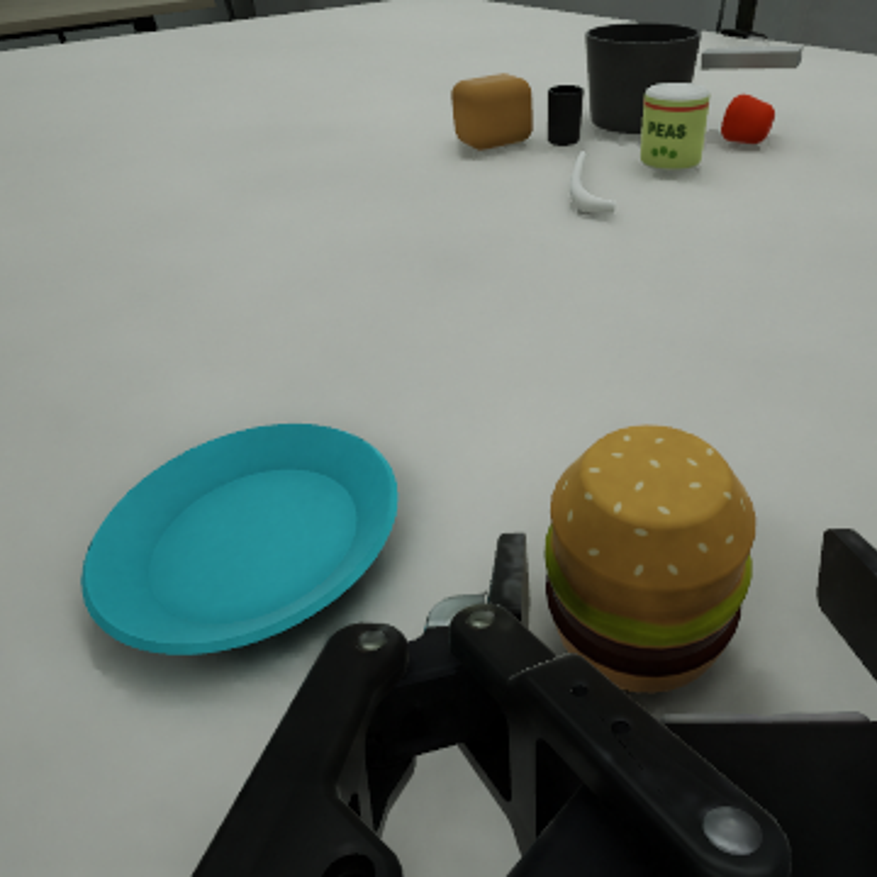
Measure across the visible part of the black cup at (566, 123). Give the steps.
Physical size ≈ 4.8 cm
Opposite edges: (566, 85), (566, 145)
Size in pixels = 145 − 85 = 60 px
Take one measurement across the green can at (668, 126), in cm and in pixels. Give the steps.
Physical size ≈ 4.4 cm
Opposite edges: (643, 124), (706, 129)
Size in pixels = √((706 − 643)² + (129 − 124)²) = 63 px
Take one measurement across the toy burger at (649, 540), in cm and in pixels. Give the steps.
Physical size ≈ 6.8 cm
Opposite edges: (640, 691), (656, 424)
Size in pixels = √((656 − 640)² + (691 − 424)²) = 267 px
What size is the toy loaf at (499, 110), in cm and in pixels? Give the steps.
Physical size ≈ 6.5 cm
Opposite edges: (453, 118), (533, 105)
Size in pixels = √((533 − 453)² + (118 − 105)²) = 81 px
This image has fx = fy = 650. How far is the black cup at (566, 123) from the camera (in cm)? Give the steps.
Depth = focal length × physical size / size in pixels = 650 × 4.8 / 60 = 52.0 cm
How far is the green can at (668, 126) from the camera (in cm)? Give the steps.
Depth = focal length × physical size / size in pixels = 650 × 4.4 / 63 = 45.4 cm
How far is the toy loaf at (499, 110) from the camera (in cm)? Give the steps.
Depth = focal length × physical size / size in pixels = 650 × 6.5 / 81 = 52.2 cm
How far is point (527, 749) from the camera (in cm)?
9.4
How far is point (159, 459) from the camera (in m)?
0.25
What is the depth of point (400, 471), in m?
0.24
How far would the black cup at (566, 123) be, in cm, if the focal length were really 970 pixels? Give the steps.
Depth = focal length × physical size / size in pixels = 970 × 4.8 / 60 = 77.6 cm
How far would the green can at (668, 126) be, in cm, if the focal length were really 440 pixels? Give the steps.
Depth = focal length × physical size / size in pixels = 440 × 4.4 / 63 = 30.7 cm
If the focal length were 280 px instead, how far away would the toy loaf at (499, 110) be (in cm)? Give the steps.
Depth = focal length × physical size / size in pixels = 280 × 6.5 / 81 = 22.5 cm
